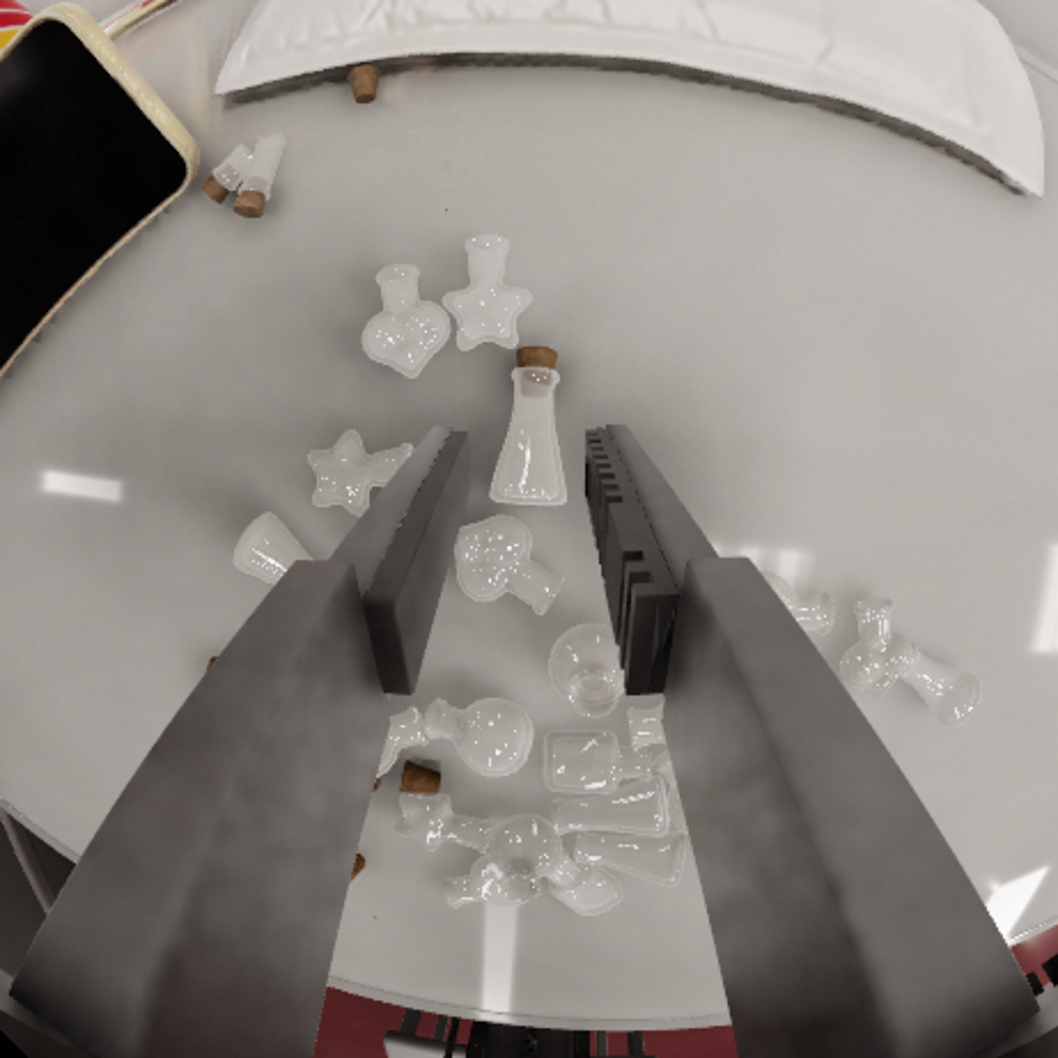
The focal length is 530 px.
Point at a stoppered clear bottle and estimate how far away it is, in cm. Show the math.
Pixel: (533, 455)
Edges: (527, 367), (527, 504)
Size in pixels = 504 - 367 = 137 px
Real size ≈ 2.8 cm
Depth = focal length * real size / size in pixels = 530 * 2.8 / 137 = 10.8 cm
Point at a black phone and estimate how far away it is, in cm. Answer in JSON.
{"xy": [81, 127], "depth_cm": 7.8}
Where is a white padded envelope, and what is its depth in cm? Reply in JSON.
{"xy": [845, 35], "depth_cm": 9.2}
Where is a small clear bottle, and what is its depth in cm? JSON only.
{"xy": [499, 304], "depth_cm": 10.6}
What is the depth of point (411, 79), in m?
0.114
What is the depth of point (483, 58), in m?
0.113
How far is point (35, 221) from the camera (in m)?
0.091
